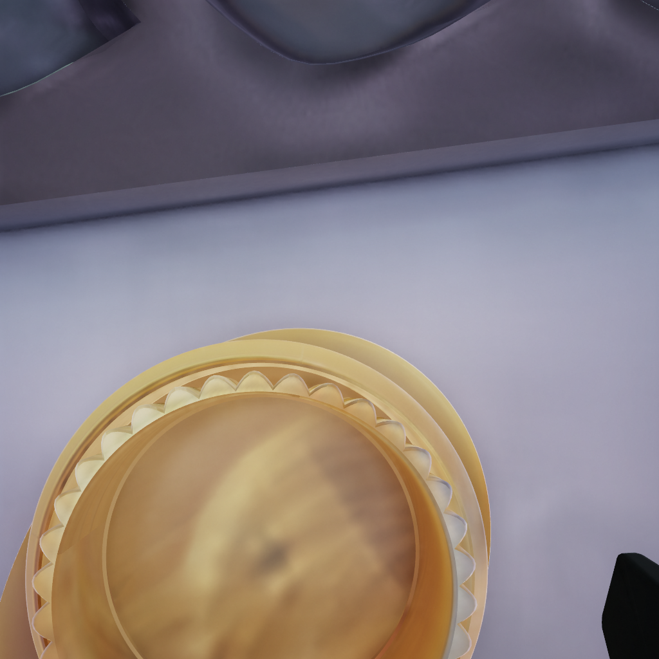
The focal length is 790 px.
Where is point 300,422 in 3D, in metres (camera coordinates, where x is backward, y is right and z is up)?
(-0.160, -0.006, -0.019)

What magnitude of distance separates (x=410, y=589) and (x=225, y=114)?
118 mm

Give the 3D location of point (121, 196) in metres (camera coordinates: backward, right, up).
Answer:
(-0.197, -0.052, 0.033)

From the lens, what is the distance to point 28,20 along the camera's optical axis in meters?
0.212

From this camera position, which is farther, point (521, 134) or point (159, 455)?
point (521, 134)

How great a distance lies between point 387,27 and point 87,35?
3.20 inches

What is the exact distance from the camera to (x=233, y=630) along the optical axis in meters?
0.156

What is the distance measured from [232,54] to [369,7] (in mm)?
48

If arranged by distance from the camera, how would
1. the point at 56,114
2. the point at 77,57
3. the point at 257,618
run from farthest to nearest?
the point at 77,57 → the point at 56,114 → the point at 257,618

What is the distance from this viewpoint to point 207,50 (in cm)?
19.4

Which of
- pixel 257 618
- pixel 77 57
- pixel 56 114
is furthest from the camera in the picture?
pixel 77 57

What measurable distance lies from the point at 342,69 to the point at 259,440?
9.6 cm

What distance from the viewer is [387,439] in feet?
0.408

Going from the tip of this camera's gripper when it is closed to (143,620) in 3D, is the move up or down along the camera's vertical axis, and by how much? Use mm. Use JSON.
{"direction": "down", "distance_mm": 19}

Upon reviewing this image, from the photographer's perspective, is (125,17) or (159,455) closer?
(159,455)

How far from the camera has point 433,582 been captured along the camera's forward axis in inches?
5.52

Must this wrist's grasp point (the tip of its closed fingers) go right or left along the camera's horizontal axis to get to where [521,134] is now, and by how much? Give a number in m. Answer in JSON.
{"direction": "right", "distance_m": 0.052}

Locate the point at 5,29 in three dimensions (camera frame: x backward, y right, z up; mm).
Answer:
(-211, -87, 80)

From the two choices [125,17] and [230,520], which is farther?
[125,17]

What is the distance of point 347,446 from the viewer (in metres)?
0.160

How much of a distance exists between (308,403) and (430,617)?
0.150 ft

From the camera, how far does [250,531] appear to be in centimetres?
15.7

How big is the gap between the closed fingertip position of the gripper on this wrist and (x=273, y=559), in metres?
0.046

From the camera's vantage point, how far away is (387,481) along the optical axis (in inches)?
6.29

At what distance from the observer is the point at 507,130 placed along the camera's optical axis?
19.7 cm

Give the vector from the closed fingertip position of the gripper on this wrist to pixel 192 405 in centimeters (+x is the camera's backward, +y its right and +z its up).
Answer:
(-1.1, -1.7, 2.6)

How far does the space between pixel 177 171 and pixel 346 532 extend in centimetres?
9.5
